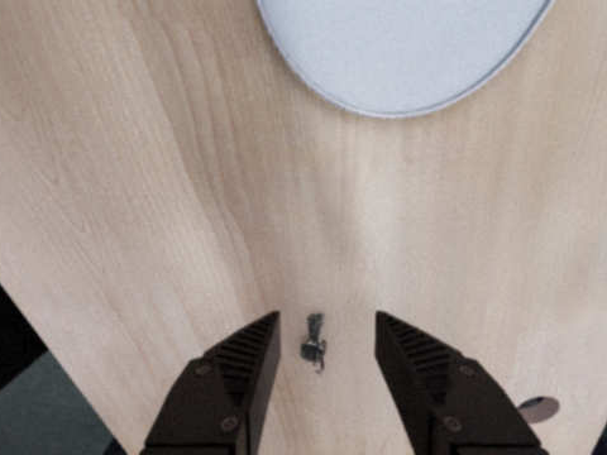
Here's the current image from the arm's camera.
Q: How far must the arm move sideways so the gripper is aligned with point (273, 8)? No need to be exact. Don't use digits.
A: left three centimetres
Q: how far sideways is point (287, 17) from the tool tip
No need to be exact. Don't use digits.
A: left two centimetres
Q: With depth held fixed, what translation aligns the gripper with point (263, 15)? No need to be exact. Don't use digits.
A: left four centimetres, up eighteen centimetres
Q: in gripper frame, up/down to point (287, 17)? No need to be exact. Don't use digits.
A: up eighteen centimetres
